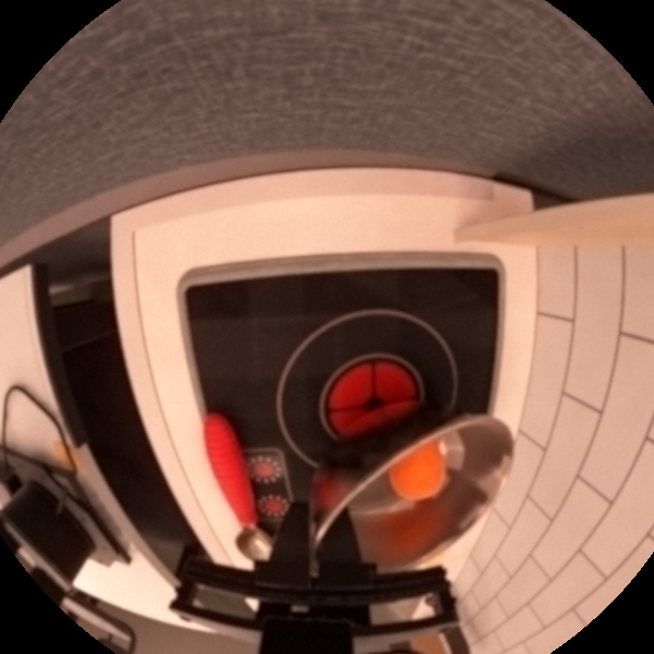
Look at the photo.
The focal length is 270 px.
[INFO] camera-to-cable located at 36,400 distance: 128 mm
[INFO] distance between the spoon located at 226,467 and the cable located at 36,400: 195 mm
[INFO] camera-to-point at 591,378 distance: 108 mm
[INFO] foreground pick, the point at 447,102 vs the spoon located at 226,467: the point at 447,102
[INFO] depth at the point at 254,488: 155 mm
[INFO] measured distance the point at 591,378 to the point at 254,488: 233 mm
